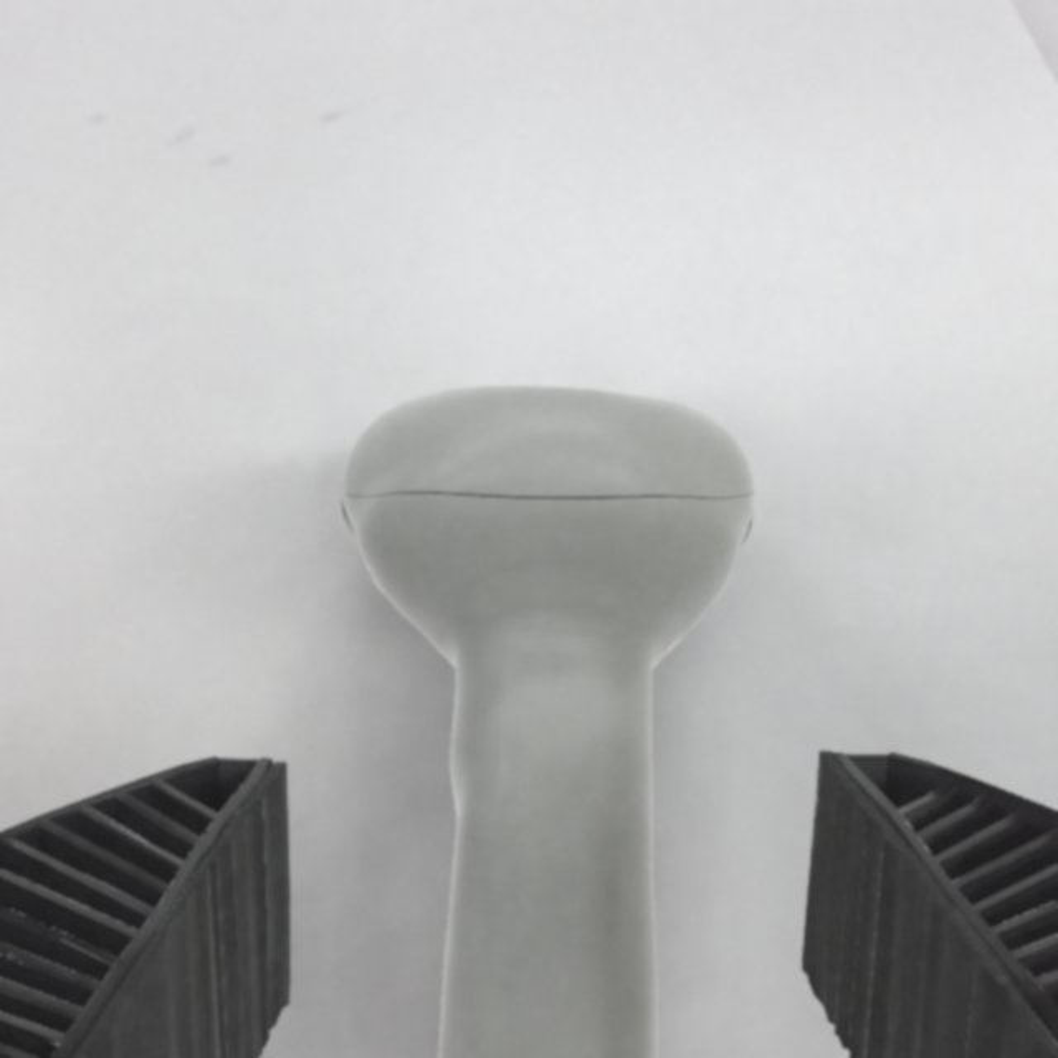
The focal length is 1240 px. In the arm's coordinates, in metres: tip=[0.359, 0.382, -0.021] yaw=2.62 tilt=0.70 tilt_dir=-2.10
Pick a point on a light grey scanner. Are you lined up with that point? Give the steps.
Light grey scanner: pixel (513, 552)
Going straight down, the gripper lands at: (544, 900)
Offset right in the picture ≈ -0.004 m
Offset up in the picture ≈ 0.041 m
Picture right, in the arm's axes = (cos(yaw), sin(yaw)) = (cos(2.62), sin(2.62)) = (-0.867, 0.498)
Picture up, in the arm's axes = (-sin(yaw), cos(yaw)) = (-0.498, -0.867)
Move = offset right × picture right + offset up × picture up = -0.004 × (-0.867, 0.498) + 0.041 × (-0.498, -0.867) = (-0.017, -0.038) m
New position = tip + move = (0.359, 0.382) + (-0.017, -0.038) = (0.342, 0.344) m
Distance to move = √((-0.017)² + (-0.038)²) = 0.042 m
Lined up (within 0.02 m)? 0.042 ≥ 0.02, so no
